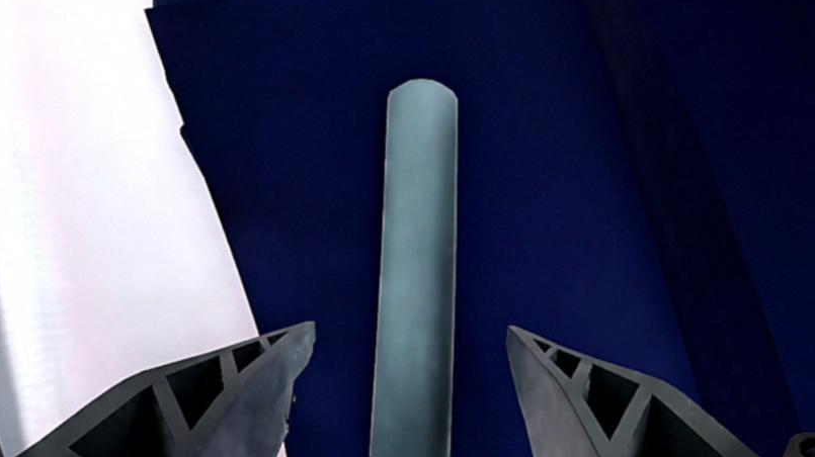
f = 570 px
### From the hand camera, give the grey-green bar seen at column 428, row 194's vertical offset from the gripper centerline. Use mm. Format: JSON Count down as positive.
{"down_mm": -24}

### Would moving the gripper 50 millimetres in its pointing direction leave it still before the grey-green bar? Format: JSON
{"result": false}

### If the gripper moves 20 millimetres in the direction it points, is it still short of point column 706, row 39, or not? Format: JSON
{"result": false}

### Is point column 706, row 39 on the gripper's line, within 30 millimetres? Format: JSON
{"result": false}

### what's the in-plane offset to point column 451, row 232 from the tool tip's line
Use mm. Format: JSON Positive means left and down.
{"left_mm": -9, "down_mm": -16}

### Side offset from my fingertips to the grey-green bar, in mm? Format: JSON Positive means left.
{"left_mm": -4}

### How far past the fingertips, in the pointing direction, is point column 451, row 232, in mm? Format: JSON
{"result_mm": 21}

